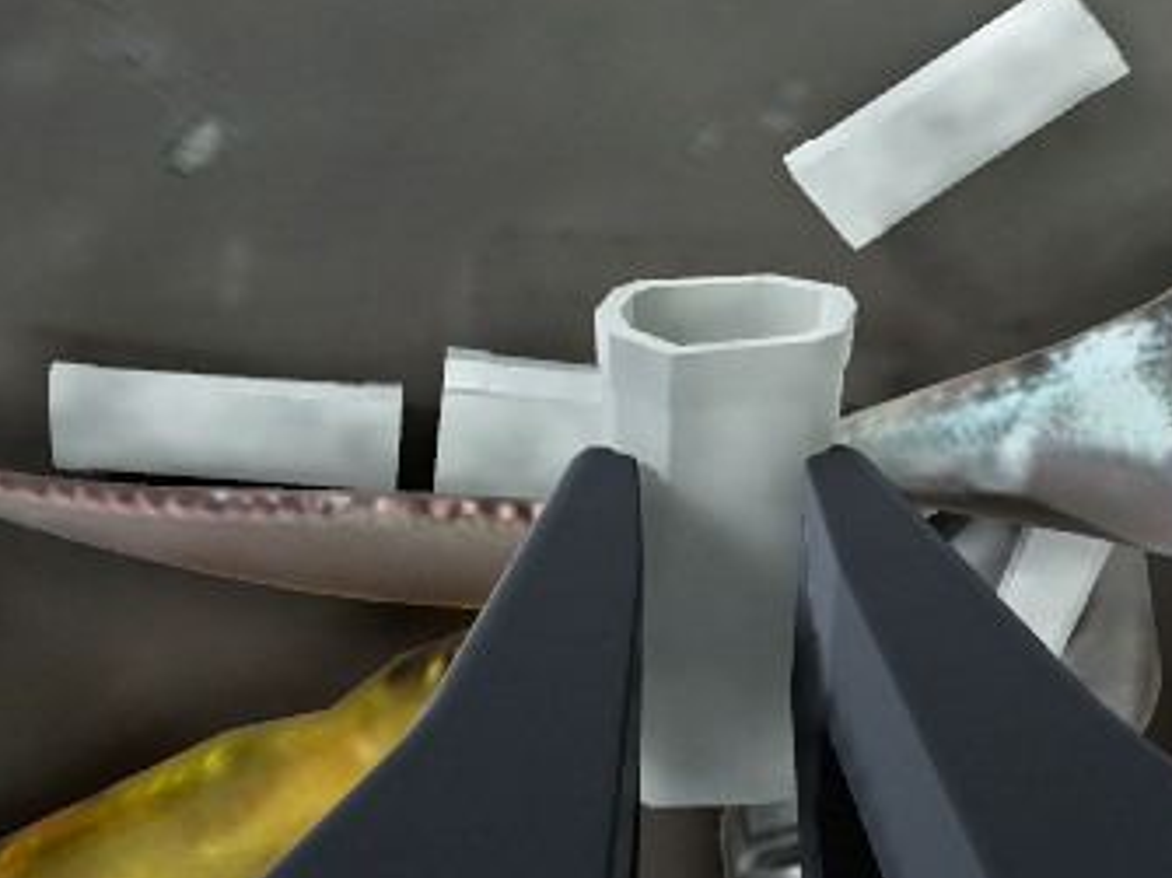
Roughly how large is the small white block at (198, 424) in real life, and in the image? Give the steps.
Actual span ~ 3.2 cm
Edge pixels: (49, 415), (398, 437)
Span in the image = sqrt((398 - 49)**2 + (437 - 415)**2) = 350 px
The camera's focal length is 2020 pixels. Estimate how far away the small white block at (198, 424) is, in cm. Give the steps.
Distance from the camera = focal length * actual span / span in the image = 2020 * 3.2 / 350 = 18.5 cm
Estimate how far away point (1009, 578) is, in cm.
18.7
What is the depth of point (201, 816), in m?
0.198
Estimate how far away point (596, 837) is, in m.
0.064
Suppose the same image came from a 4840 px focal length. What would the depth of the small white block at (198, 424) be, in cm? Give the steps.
Distance from the camera = focal length * actual span / span in the image = 4840 * 3.2 / 350 = 44.3 cm
